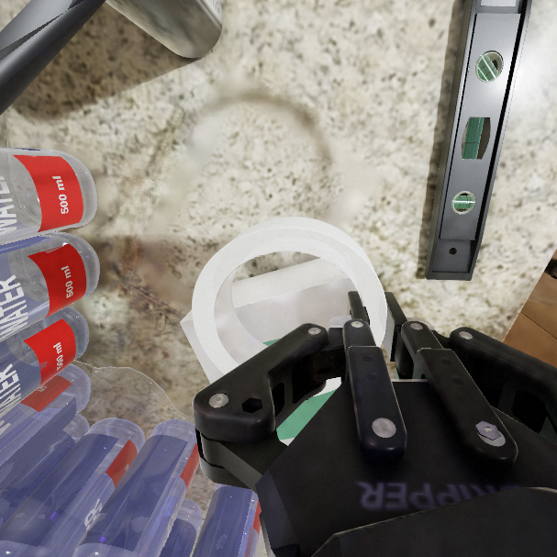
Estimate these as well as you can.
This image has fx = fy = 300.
| the black spirit level at (482, 99) distance from fingertips | 17.4 cm |
